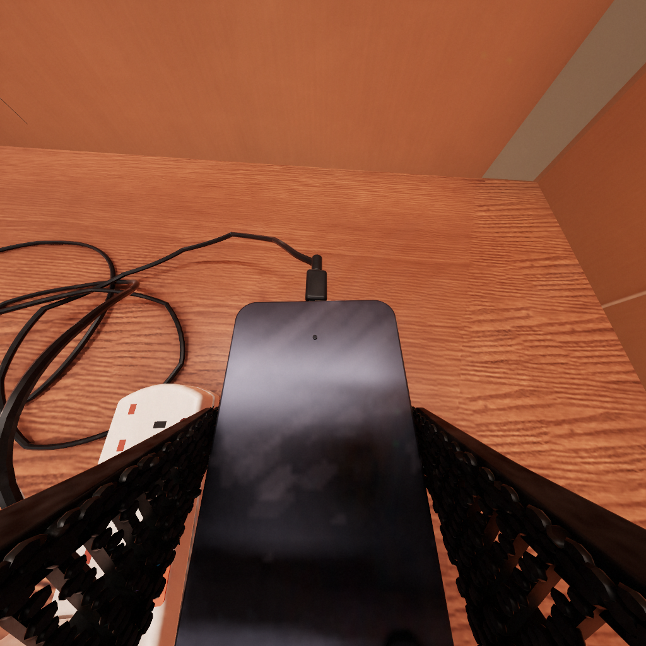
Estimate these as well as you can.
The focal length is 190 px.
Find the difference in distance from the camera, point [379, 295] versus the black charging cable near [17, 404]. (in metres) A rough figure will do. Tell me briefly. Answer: 0.14 m, approximately.
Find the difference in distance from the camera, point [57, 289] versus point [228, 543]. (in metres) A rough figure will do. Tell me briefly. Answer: 0.14 m, approximately.
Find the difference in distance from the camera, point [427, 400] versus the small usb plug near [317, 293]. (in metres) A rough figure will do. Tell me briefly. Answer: 0.07 m, approximately.
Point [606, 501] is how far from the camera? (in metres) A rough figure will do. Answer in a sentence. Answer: It's roughly 0.14 m from the lens.
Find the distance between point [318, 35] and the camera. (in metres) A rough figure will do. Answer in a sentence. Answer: That's 0.19 m.
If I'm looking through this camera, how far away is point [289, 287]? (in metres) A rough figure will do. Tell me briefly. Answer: Somewhere near 0.21 m.
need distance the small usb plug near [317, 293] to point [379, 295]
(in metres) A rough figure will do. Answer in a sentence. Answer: My estimate is 0.13 m.
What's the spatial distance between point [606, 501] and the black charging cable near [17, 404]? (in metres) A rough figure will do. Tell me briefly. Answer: Straight line: 0.35 m.
